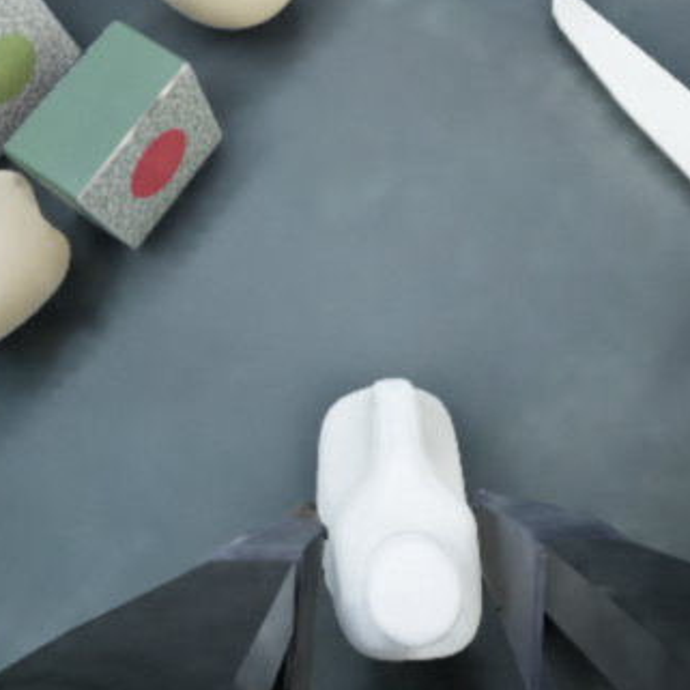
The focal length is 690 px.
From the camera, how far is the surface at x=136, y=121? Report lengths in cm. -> roughly 13.5 centimeters
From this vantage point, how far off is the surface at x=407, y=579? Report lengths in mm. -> roughly 88 millimeters
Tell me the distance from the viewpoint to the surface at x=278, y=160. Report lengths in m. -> roughly 0.172 meters
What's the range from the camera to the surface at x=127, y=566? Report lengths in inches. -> roughly 6.4 inches
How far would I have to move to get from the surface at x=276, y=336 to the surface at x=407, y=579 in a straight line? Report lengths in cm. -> roughly 8.7 centimeters
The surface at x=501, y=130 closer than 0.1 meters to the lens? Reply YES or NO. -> NO
